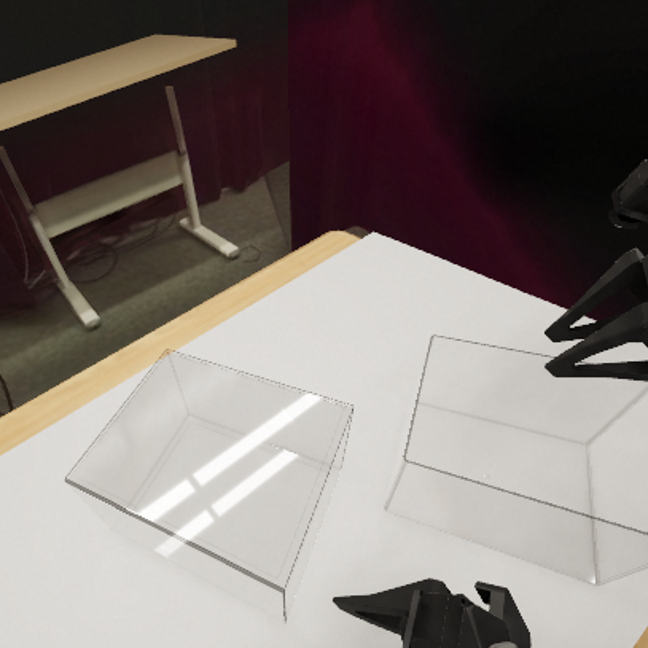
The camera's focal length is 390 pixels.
[request] Is the clear plastic container @ (610, 518) in excess of 7 inches from the lens? Answer in JSON.
[reply] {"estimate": true}
[request] Is pixel (624, 365) in excess of 10 inches from the lens? Answer in JSON.
[reply] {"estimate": true}
[request] Is the clear plastic case @ (201, 460) in excess of 4 inches from the lens? Answer in JSON.
[reply] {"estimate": true}
[request] Is pixel (642, 324) in excess of 5 inches from the lens? Answer in JSON.
[reply] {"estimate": true}
[request] Is pixel (580, 352) in excess of 6 inches from the lens? Answer in JSON.
[reply] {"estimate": true}
[request] Is pixel (459, 605) in excess of 2 inches from the lens? Answer in JSON.
[reply] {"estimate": true}
[request] Which is the more distant of pixel (346, 604) and pixel (637, 293)? Answer in JSON.
[reply] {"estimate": "pixel (637, 293)"}
